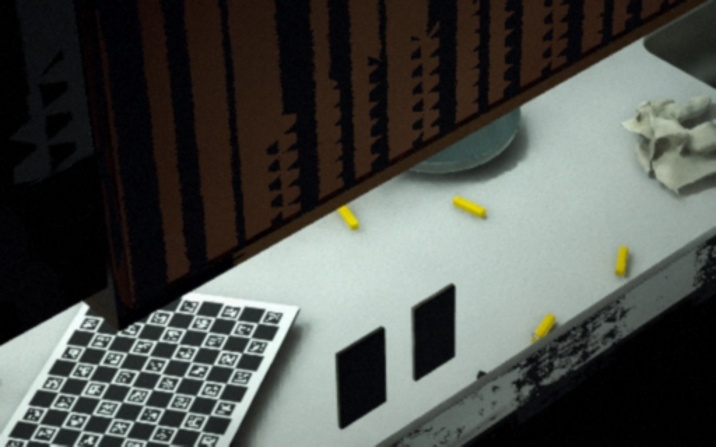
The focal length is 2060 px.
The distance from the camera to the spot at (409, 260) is 2.86 m.
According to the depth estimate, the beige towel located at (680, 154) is 2.98 m from the camera.
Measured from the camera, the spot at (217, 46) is 1.93 m away.
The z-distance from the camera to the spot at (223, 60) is 1.95 m.
